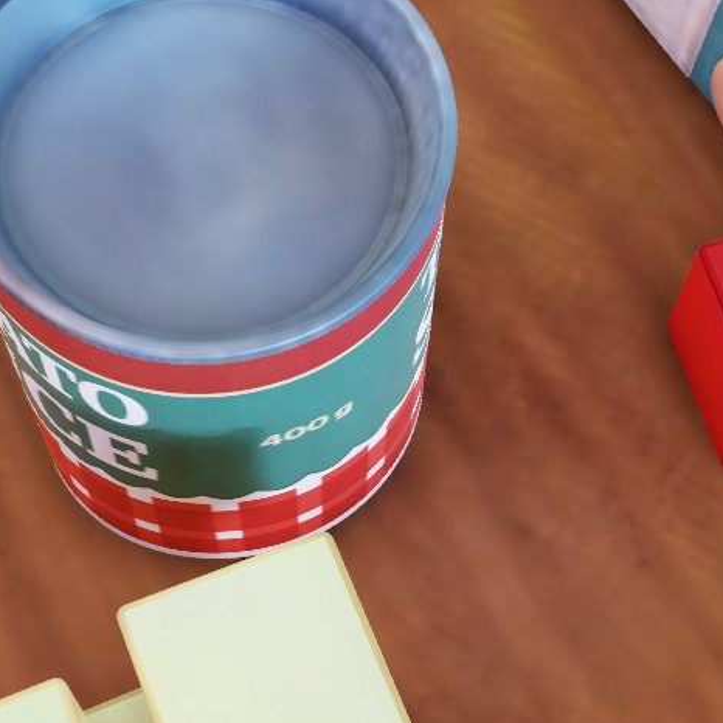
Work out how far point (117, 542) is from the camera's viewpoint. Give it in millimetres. approximately 272 mm
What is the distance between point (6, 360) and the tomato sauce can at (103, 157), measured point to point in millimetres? approximately 75 mm
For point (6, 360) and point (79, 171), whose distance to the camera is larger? point (6, 360)
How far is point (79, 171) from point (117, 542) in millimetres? approximately 76 mm
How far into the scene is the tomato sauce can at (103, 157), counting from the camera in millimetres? approximately 220 mm
